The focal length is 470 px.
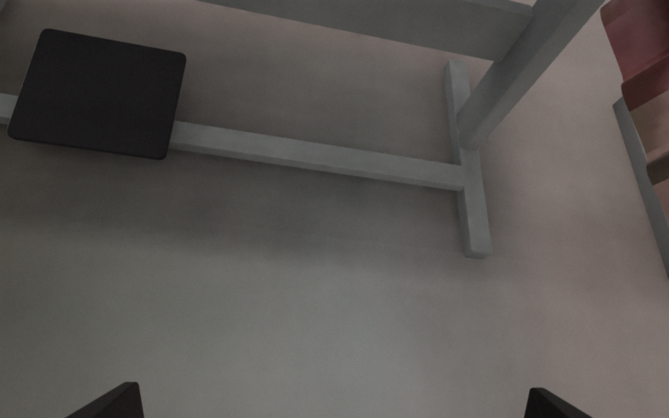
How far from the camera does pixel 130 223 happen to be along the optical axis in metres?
0.809

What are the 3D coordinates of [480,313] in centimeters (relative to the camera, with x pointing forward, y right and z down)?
(87.7, 27.5, 19.6)

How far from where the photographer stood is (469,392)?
31.61 inches

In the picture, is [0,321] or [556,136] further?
[556,136]

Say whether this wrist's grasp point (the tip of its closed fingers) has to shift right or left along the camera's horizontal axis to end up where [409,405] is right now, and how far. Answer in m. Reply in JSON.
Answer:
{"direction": "right", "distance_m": 0.124}

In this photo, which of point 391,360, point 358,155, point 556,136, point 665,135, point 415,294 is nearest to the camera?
point 665,135

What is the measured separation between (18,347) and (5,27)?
2.144ft

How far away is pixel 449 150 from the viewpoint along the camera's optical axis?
1.046 m

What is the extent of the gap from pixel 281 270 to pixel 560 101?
870mm

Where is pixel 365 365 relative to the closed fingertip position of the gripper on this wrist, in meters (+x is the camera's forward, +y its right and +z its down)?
(0.676, 0.052, 0.218)

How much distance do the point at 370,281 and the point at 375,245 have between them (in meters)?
0.073

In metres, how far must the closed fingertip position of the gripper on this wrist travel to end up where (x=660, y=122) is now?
0.352

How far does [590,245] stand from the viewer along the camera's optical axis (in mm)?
1010

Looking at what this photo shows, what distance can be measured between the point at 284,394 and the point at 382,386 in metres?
0.164

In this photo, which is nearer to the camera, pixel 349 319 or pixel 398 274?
pixel 349 319

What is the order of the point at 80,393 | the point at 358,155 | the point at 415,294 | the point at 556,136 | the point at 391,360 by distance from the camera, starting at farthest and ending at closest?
1. the point at 556,136
2. the point at 358,155
3. the point at 415,294
4. the point at 391,360
5. the point at 80,393

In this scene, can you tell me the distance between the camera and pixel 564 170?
109.5 centimetres

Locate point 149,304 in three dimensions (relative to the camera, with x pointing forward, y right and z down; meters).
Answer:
(0.754, -0.299, 0.154)

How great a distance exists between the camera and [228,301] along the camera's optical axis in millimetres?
784

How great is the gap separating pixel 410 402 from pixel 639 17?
0.641 metres

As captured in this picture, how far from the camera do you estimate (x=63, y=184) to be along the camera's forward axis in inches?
32.04

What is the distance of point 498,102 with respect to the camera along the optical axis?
2.880 feet

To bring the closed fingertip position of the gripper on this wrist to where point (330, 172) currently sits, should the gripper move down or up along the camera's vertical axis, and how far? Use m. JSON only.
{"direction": "up", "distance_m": 0.120}

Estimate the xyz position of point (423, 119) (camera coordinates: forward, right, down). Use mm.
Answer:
(1072, 205, -205)

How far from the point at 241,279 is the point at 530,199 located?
65.4 cm

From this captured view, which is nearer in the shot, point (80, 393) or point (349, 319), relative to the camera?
point (80, 393)

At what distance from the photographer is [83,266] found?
758 millimetres
